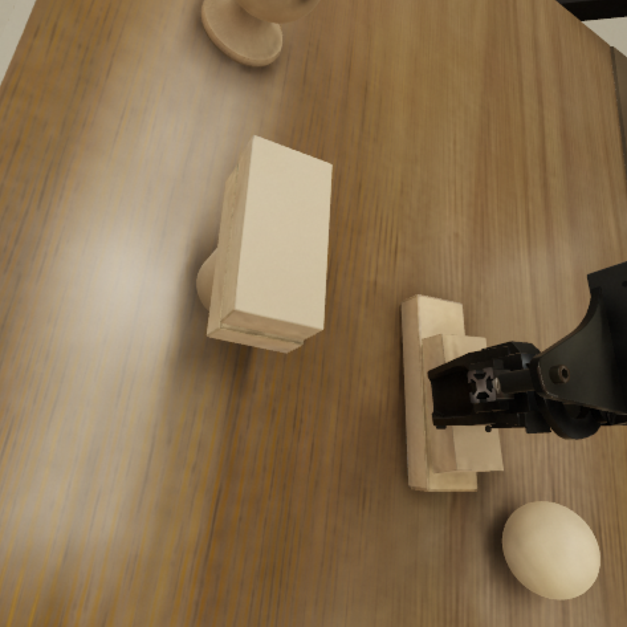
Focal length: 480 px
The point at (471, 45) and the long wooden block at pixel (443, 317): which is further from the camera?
point at (471, 45)
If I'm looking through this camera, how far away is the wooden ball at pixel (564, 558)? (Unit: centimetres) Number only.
20.6
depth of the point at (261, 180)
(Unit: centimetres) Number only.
15.3
